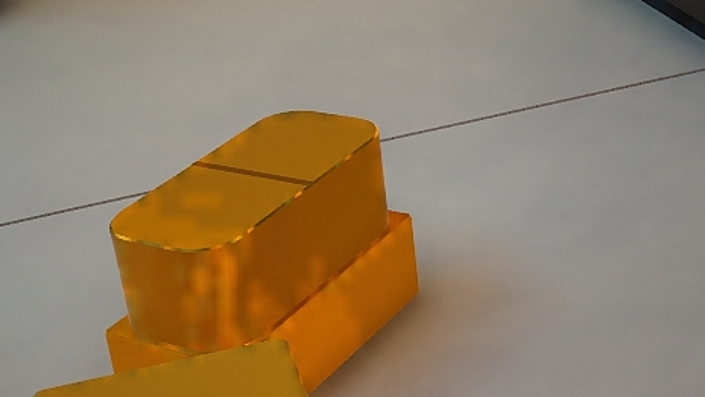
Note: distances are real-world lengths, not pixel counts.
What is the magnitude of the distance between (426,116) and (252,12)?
0.118 meters

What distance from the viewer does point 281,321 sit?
26.4cm

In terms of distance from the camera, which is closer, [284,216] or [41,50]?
[284,216]

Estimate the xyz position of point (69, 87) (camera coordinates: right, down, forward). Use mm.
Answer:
(-87, -34, 444)

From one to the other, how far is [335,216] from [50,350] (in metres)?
0.072

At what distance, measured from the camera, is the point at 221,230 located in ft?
0.832

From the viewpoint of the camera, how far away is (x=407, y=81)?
0.417 metres

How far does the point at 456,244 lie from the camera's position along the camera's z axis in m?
0.324

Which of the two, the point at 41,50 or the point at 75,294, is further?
the point at 41,50

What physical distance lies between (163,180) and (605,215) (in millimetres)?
116

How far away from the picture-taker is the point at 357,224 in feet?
0.927

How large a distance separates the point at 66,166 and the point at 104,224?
0.041 m

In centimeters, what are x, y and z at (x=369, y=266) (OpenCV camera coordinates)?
(0.3, 1.4, 28.6)

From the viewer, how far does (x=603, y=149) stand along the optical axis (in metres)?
0.360

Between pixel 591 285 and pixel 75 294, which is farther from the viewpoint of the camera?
pixel 75 294

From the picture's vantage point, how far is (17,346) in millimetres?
305

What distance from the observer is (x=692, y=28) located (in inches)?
16.77
